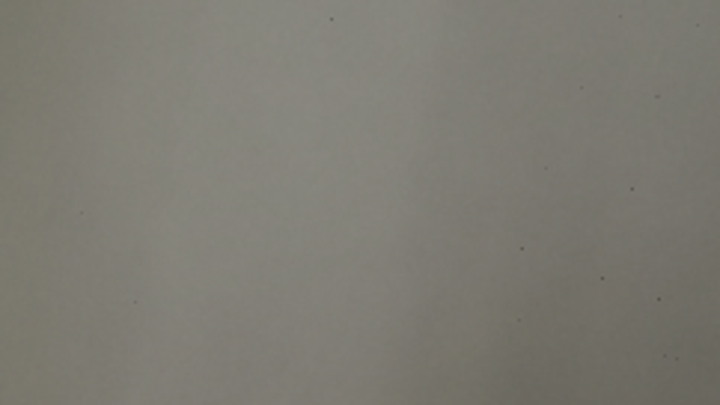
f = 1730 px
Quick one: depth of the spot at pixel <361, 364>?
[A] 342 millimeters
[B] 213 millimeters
[B]
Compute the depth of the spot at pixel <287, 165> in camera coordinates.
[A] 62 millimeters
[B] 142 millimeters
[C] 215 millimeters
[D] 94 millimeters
[C]
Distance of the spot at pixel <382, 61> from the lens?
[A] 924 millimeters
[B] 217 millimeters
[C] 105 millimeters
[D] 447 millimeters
[B]
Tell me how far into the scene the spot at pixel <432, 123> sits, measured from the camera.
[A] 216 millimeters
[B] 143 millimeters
[A]
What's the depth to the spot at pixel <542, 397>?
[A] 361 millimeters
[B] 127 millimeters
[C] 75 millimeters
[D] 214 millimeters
[D]
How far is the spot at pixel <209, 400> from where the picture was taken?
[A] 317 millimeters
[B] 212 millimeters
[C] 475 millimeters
[B]
